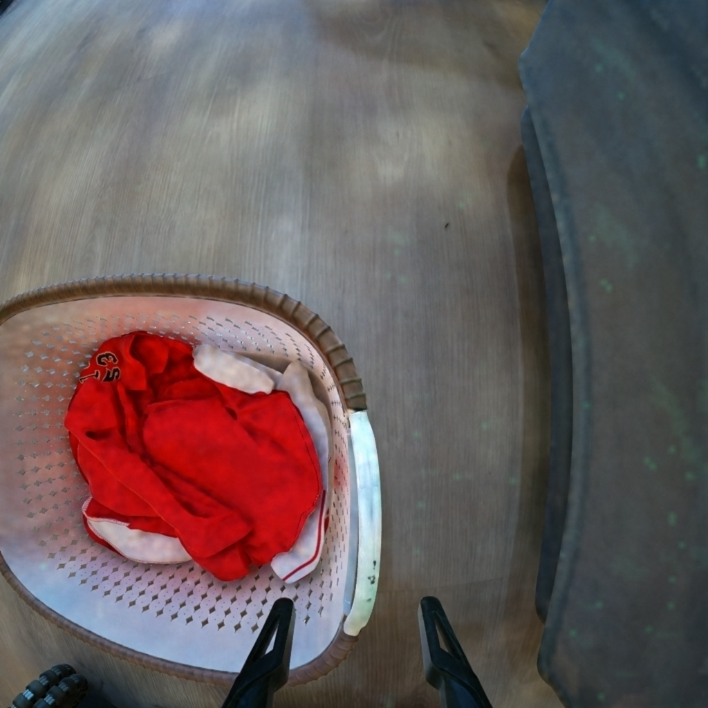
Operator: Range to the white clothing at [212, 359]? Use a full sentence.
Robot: From where the picture was taken, the white clothing at [212, 359] is about 24.4 centimetres away.
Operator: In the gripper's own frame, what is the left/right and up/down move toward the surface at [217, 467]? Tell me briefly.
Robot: Move 10.2 centimetres to the left and 4.9 centimetres down.
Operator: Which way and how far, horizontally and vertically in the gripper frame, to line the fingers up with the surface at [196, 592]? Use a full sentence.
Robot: The gripper should go 12.7 centimetres to the left and 14.6 centimetres down.
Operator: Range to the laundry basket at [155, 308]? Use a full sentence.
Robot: From where the picture was taken, the laundry basket at [155, 308] is about 18.6 centimetres away.
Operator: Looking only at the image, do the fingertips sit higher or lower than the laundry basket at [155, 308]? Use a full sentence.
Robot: The fingertips are lower in the image.
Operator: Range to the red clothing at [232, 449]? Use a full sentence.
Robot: From where the picture was taken, the red clothing at [232, 449] is about 24.0 centimetres away.
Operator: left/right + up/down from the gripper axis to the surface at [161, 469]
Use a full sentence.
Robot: The gripper should go 14.8 centimetres to the left and 5.2 centimetres down.
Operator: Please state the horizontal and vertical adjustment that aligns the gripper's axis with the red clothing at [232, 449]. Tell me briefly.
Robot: Shift 8.8 centimetres to the left and 3.5 centimetres down.
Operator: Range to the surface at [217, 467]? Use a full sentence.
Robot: From where the picture was taken, the surface at [217, 467] is about 24.1 centimetres away.
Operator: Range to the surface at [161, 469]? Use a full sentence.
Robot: From where the picture was taken, the surface at [161, 469] is about 23.5 centimetres away.
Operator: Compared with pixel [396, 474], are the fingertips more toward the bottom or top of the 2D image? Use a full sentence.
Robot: The fingertips are closer to the bottom edge than pixel [396, 474].
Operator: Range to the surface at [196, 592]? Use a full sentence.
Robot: From where the picture was taken, the surface at [196, 592] is about 22.2 centimetres away.
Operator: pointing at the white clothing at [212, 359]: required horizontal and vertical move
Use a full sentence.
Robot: The sideways and vertical offset from the gripper's axis to the white clothing at [212, 359] is 10.3 centimetres to the left and 2.5 centimetres up.
